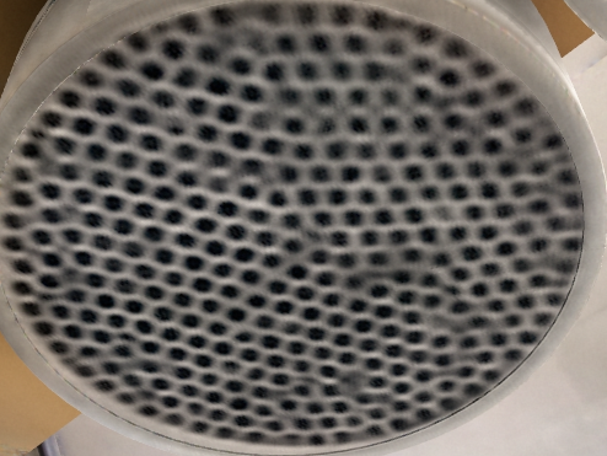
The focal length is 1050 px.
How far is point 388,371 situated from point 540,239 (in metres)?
0.031

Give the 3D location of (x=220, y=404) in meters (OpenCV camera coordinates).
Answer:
(-0.012, 0.027, 0.158)

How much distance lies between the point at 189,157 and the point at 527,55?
4.2cm

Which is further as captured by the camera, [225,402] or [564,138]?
[225,402]

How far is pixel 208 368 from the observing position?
15.3cm

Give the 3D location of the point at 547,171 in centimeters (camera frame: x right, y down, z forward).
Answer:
(3.1, -0.7, 13.2)

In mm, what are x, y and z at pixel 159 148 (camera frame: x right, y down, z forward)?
(-18, -10, 129)

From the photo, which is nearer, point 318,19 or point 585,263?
point 318,19

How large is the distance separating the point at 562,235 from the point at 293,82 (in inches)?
1.67

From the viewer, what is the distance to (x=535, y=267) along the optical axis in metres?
0.142

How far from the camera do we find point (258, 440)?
16.3 centimetres

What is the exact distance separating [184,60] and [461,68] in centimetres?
3.2

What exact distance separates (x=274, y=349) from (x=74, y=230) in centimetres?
3.4

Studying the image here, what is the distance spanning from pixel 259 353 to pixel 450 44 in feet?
0.179

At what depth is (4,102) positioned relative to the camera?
0.125 metres

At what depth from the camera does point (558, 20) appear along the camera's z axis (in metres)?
0.176

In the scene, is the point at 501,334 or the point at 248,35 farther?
the point at 501,334

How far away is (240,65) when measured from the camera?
0.122 m

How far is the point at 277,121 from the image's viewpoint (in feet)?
0.415

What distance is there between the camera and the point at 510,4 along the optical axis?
0.423 feet

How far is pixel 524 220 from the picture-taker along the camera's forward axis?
137mm
